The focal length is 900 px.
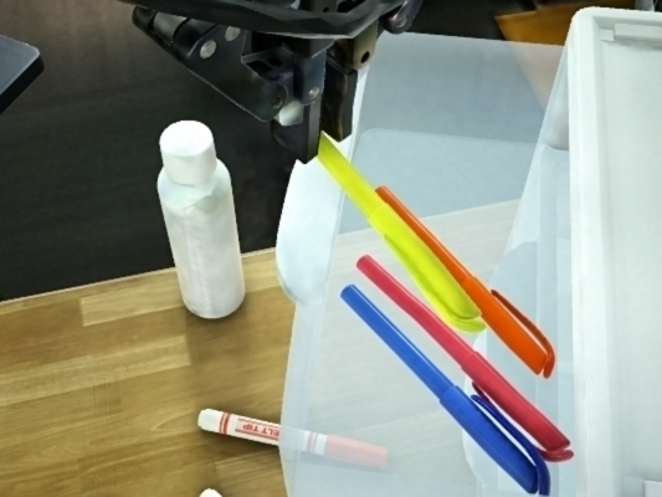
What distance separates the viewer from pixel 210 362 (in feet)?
2.238

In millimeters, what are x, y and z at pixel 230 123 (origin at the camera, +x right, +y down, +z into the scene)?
(-211, -261, 1884)

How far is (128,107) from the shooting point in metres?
1.913

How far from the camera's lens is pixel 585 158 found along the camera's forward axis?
0.393 metres

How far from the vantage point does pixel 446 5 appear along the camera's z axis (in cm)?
211.2

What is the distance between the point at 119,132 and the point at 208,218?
4.377ft

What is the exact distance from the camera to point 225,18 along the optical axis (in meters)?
0.149

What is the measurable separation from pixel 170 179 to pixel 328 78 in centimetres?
26.9

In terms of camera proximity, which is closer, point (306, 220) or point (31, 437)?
point (306, 220)

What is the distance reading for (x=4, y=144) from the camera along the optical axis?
1.850 meters

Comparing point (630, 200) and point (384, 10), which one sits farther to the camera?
point (630, 200)

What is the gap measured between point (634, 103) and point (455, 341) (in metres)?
0.138

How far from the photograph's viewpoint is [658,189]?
38.9 cm

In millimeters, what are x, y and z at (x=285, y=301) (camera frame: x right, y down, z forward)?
(-36, 42, 715)

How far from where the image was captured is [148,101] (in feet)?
6.314

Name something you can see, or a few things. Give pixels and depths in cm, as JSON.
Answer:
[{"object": "yellow marker", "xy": [331, 159], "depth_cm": 35.9}, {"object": "orange capped white marker", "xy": [216, 425], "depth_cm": 63.7}, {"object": "white cylindrical container", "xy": [214, 226], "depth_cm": 61.4}, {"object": "blue marker", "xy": [352, 292], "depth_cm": 44.1}]

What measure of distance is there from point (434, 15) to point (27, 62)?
137.6cm

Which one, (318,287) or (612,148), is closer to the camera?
(318,287)
